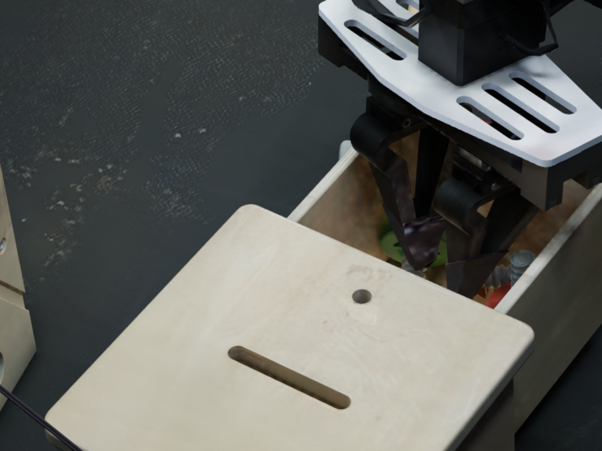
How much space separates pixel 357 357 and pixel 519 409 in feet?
0.380

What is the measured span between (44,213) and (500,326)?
0.309 meters

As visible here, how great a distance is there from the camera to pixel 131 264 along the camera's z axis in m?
1.263

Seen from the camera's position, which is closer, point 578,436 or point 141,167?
point 578,436

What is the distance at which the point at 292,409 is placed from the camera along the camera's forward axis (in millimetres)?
1047

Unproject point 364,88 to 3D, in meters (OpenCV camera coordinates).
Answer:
(0.033, -0.071, 1.339)

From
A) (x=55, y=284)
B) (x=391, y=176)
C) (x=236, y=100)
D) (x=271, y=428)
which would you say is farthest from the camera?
(x=236, y=100)

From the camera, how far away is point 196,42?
54.06 inches

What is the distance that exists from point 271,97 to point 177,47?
66mm

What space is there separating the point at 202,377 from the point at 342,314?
66 mm

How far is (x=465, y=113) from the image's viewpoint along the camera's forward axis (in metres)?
1.074

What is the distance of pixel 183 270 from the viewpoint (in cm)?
110.5

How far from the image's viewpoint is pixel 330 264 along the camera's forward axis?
110.2 centimetres

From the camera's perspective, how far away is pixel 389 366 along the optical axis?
1.060m

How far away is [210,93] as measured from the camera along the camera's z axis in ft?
4.412

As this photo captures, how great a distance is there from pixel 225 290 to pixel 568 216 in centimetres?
16.9

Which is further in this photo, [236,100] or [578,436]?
[236,100]

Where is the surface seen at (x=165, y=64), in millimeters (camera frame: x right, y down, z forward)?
(-72, -85, 1363)

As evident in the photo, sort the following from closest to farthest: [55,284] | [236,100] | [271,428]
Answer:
1. [271,428]
2. [55,284]
3. [236,100]

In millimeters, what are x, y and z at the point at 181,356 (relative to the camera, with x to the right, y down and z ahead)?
(-49, 54, 1071)

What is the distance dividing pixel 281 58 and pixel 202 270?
0.279m

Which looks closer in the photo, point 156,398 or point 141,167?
point 156,398

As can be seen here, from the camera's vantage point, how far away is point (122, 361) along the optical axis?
1072 millimetres
